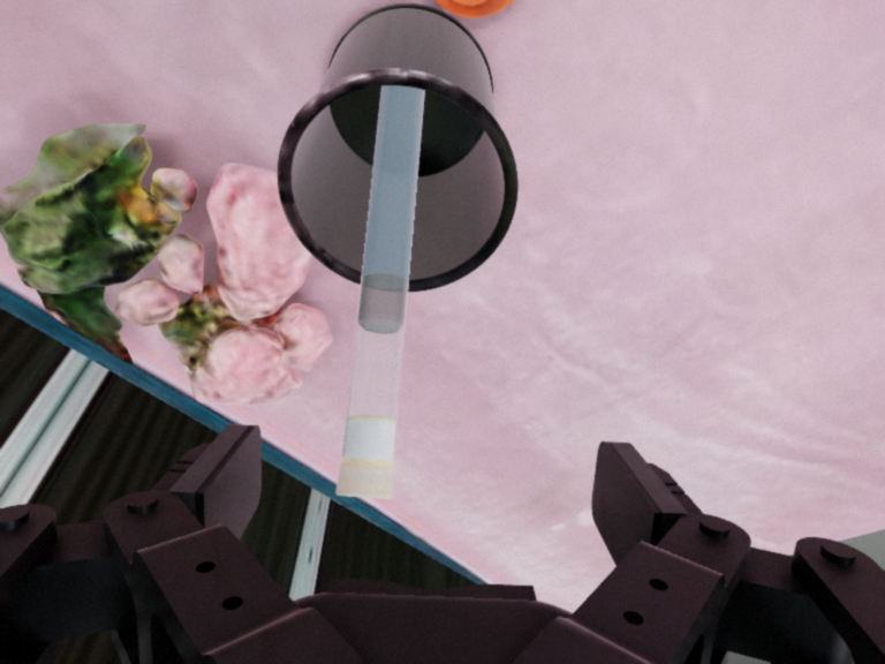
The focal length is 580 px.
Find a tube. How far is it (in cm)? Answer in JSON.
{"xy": [392, 266], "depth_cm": 22.8}
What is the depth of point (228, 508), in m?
0.124
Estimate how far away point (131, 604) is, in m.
0.099
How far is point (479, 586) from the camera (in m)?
0.089
